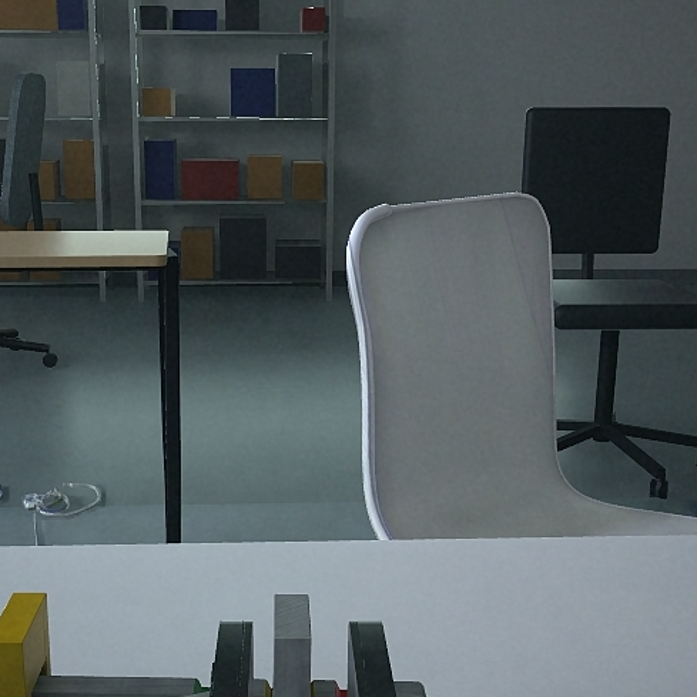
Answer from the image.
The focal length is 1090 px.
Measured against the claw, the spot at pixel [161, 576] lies left.
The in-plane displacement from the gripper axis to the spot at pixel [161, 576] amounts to 6.8 centimeters to the left and 13.1 centimeters down.
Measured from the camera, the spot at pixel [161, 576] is 57.5 centimeters away.
